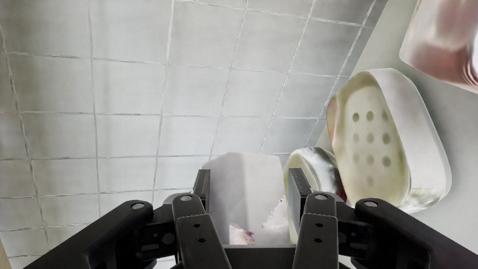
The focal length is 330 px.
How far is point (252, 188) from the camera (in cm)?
16.6
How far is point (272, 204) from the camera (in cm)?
16.3
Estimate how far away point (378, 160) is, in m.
0.28
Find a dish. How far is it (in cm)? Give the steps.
Location: (370, 161)
Edges: (335, 159), (434, 126)
Apparent size = √((434 - 335)² + (159 - 126)²) = 104 px
True size ≈ 9.2 cm
Depth = focal length × true size / apparent size = 330 × 9.2 / 104 = 29.2 cm
